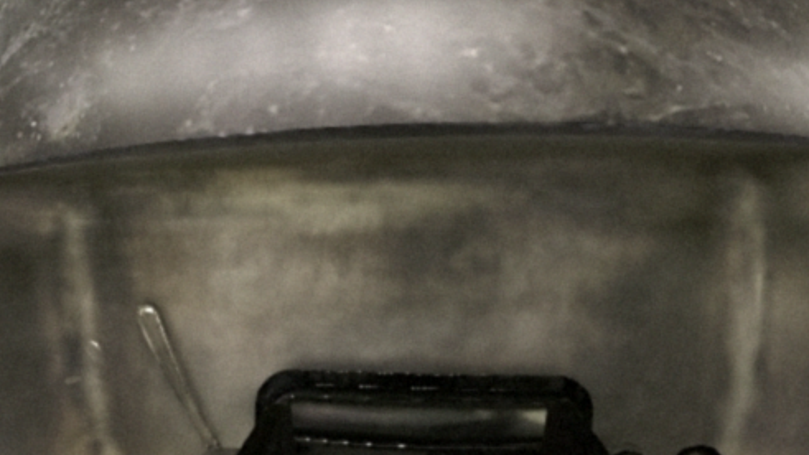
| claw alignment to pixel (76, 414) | Left: 26 cm / down: 9 cm |
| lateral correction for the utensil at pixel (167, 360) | Left |
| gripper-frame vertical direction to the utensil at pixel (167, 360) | Down |
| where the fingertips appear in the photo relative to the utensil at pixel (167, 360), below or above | Below |
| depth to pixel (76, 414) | 21 cm |
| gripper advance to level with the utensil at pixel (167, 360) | 9 cm |
